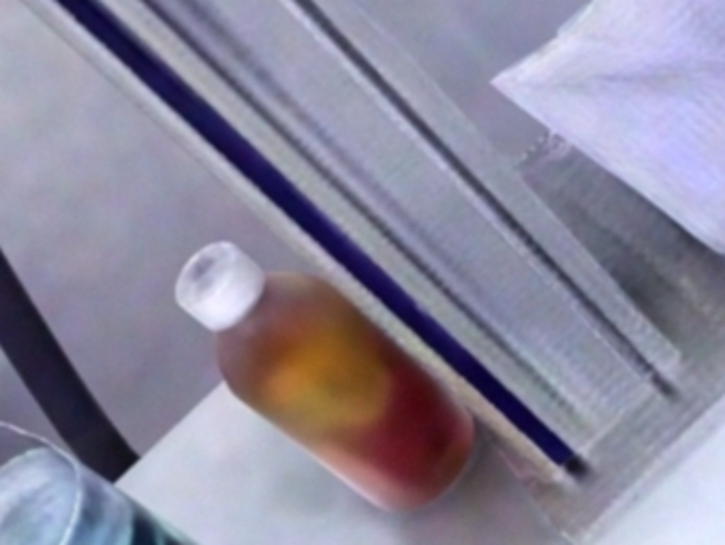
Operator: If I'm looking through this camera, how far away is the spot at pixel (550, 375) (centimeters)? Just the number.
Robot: 61.5
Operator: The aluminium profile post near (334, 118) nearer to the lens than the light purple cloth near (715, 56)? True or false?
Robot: true
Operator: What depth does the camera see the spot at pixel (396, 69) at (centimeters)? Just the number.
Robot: 53.1
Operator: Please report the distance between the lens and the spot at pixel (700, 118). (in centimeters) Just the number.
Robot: 62.4
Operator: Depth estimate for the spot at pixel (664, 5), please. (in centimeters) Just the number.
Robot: 65.6
